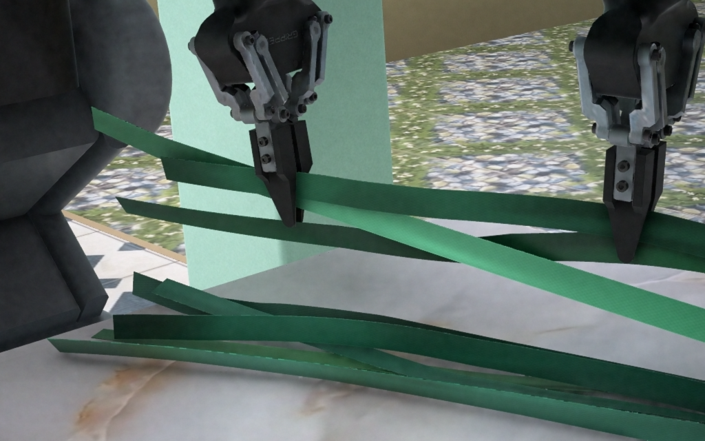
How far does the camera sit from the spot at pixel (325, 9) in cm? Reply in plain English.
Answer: The spot at pixel (325, 9) lies at roughly 173 cm from the camera.
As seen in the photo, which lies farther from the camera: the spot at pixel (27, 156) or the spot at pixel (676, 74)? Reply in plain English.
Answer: Of the spot at pixel (27, 156) and the spot at pixel (676, 74), the one farther from the camera is the spot at pixel (27, 156).
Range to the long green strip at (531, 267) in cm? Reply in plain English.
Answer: Looking through the camera, the long green strip at (531, 267) is about 68 cm away.
